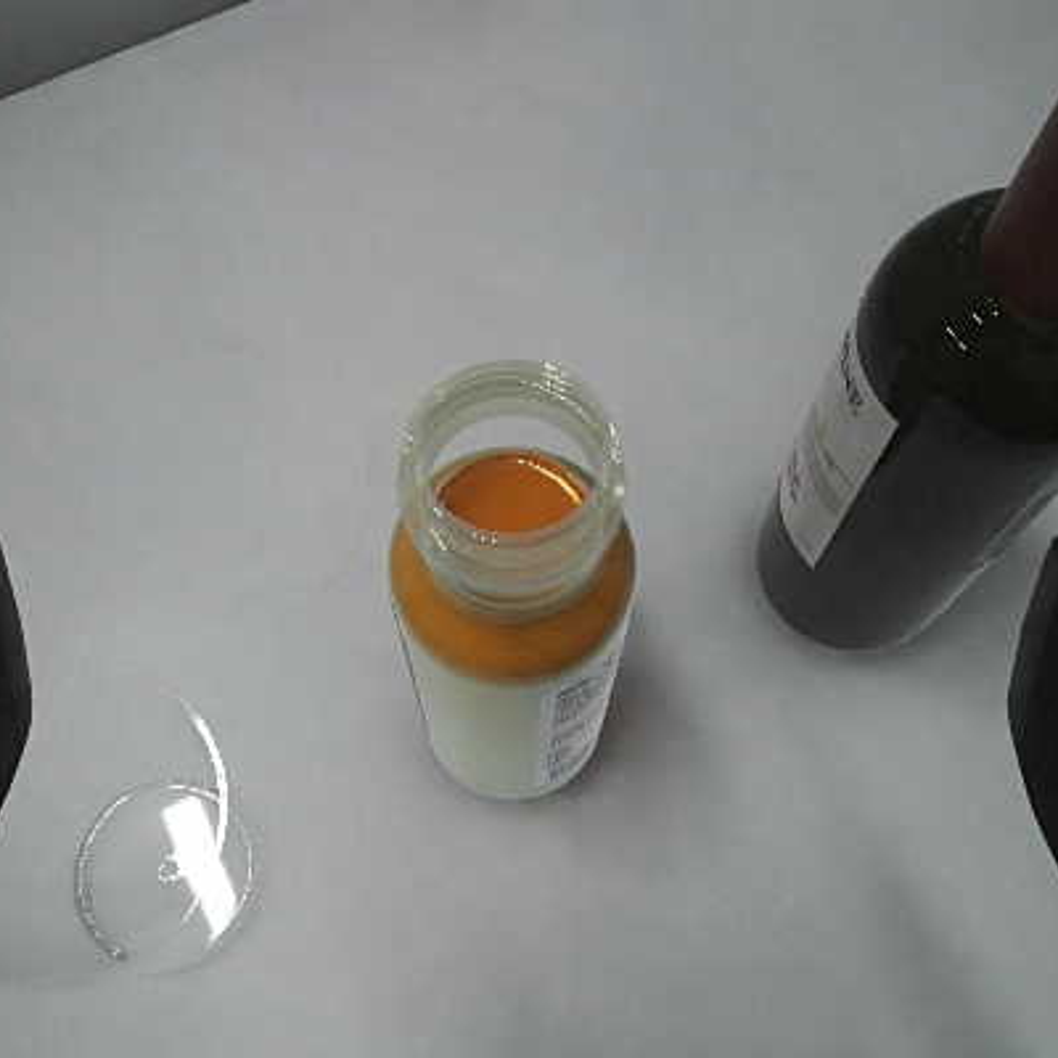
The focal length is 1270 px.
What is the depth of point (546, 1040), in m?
0.35
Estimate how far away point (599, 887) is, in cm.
36.9
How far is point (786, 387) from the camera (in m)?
0.43
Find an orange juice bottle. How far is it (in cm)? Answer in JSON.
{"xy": [488, 562], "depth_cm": 21.6}
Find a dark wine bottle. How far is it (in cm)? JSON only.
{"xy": [1030, 342], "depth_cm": 24.3}
